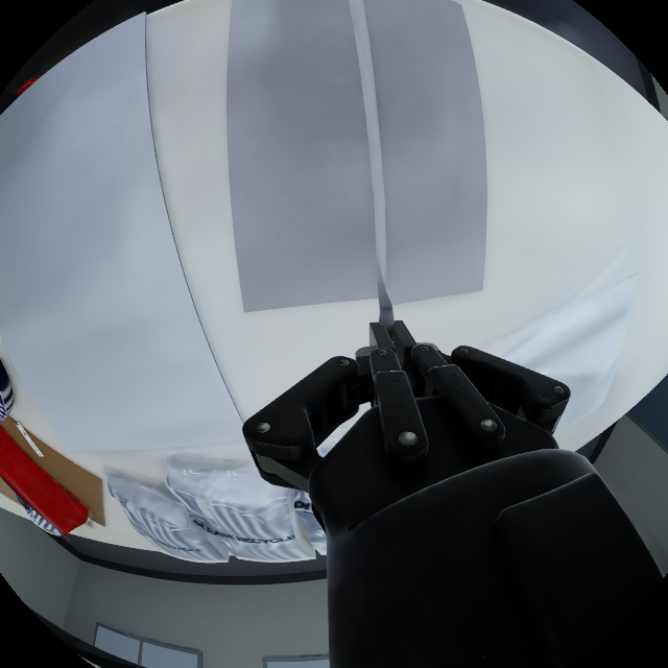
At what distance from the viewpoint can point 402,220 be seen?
0.296m

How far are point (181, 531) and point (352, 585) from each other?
0.609 m

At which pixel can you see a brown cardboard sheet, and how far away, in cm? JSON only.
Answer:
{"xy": [67, 476], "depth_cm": 43.1}

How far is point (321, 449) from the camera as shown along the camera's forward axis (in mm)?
415

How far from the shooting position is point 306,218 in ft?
1.011

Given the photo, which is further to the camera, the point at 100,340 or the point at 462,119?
the point at 100,340

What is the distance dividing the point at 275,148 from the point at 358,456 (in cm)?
32.0

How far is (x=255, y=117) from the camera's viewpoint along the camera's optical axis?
24.8 cm

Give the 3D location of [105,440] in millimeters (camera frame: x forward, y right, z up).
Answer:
(395, -441, -207)

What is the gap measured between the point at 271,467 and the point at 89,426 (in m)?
0.548

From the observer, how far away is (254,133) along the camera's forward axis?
256 mm

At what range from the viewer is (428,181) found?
0.288 metres

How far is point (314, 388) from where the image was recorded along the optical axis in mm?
106

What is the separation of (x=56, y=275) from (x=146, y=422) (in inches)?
11.04

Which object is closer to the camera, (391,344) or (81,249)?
(391,344)

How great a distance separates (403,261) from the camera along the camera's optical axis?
31.6cm

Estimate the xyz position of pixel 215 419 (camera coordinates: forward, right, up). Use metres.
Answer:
(0.402, -0.185, -0.133)
